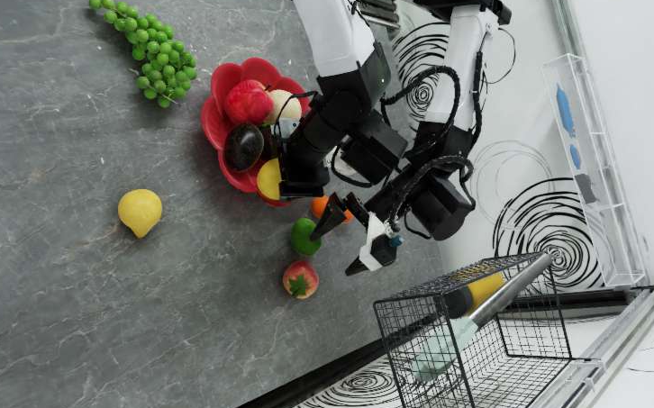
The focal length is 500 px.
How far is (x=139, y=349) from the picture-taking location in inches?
25.67

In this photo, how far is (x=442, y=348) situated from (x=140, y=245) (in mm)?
418

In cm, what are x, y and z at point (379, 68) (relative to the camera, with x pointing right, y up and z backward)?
(6.1, 15.7, -57.7)

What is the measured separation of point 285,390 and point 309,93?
492 millimetres

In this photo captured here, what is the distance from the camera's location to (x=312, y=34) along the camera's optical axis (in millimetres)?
541

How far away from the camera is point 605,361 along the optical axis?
654 mm

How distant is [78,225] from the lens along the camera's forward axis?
2.069 feet

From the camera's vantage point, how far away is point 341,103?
571 mm

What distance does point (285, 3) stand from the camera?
997 millimetres

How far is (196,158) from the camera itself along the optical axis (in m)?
0.78

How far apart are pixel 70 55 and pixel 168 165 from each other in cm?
19.3

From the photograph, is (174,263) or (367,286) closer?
(174,263)

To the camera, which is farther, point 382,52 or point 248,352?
point 248,352

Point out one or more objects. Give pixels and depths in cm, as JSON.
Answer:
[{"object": "dark avocado", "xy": [246, 155], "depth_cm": 76.4}, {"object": "red strawberry", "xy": [306, 281], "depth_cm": 81.9}, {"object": "black wire basket", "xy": [449, 323], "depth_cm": 48.9}, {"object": "red apple", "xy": [240, 106], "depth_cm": 78.9}, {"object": "yellow pear", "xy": [148, 210], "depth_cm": 64.6}]

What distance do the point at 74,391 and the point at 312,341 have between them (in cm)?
39.0

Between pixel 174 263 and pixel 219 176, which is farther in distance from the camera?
pixel 219 176

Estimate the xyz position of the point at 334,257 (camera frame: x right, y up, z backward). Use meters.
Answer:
(0.014, -0.101, -0.949)

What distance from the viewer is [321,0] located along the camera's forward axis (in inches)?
20.10
